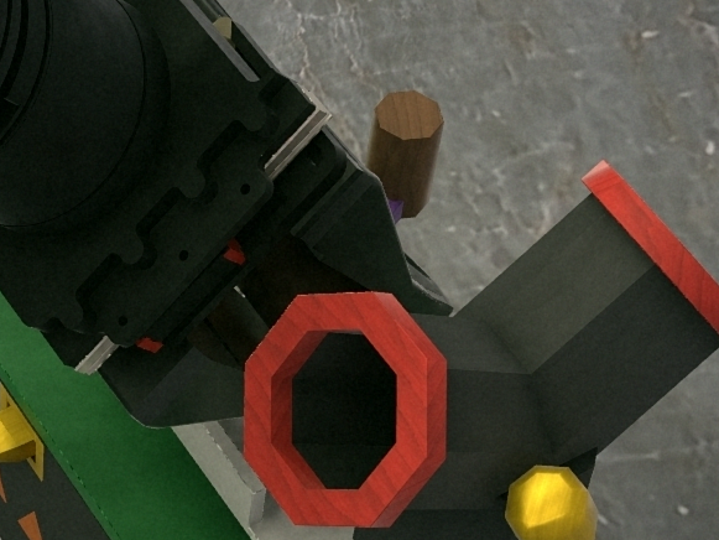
Let me check the distance from pixel x=61, y=78 to the dark grey branching pipe @ x=531, y=404.
A: 12.2 cm
B: 25.2 cm
Answer:
A
Let me check the distance from pixel x=522, y=373 to pixel x=374, y=39.
A: 45.3 cm
B: 96.0 cm
C: 65.9 cm
D: 139.9 cm
Answer:
A
Let me check the distance from pixel x=605, y=82 to pixel x=342, y=379.
A: 97.1 cm
B: 44.2 cm
C: 20.1 cm
Answer:
B
Let me check the distance from pixel x=587, y=5 to pixel x=126, y=104.
A: 70.6 cm
B: 48.0 cm
Answer:
B
camera to the dark grey branching pipe @ x=531, y=404 distance pls
A: 38.6 cm
B: 25.8 cm
C: 57.7 cm
D: 86.2 cm
Answer:
C
Let me know whether pixel x=374, y=39 is farther from the camera than 50 cm.
A: Yes
B: No
Answer:
A
Which of these is closer to the viewer: pixel x=587, y=5 or pixel x=522, y=373?
A: pixel x=587, y=5
B: pixel x=522, y=373
Answer:
B
